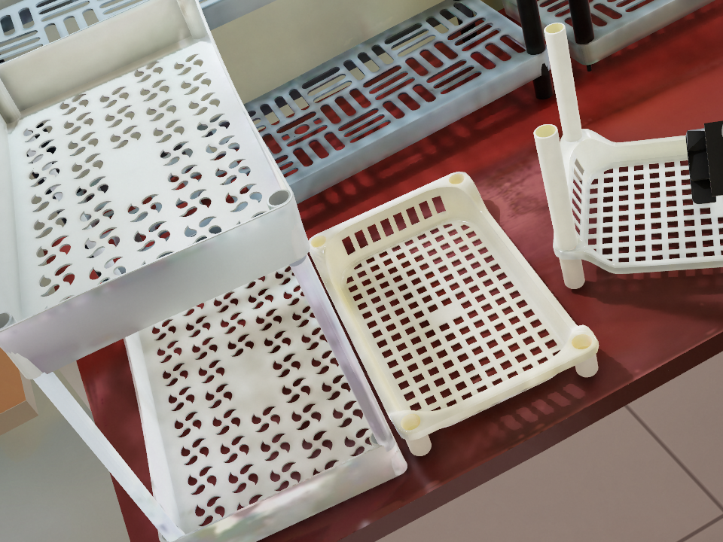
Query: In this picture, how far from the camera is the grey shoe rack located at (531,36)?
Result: 112 cm
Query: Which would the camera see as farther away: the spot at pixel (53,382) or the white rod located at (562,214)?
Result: the white rod located at (562,214)
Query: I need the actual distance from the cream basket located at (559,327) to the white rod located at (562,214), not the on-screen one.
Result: 10 cm
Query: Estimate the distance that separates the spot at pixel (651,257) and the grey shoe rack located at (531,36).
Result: 33 cm
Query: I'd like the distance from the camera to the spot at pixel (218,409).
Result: 95 cm
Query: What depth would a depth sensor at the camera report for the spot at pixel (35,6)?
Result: 107 cm
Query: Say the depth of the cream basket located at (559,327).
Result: 90 cm
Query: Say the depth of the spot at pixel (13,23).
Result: 105 cm
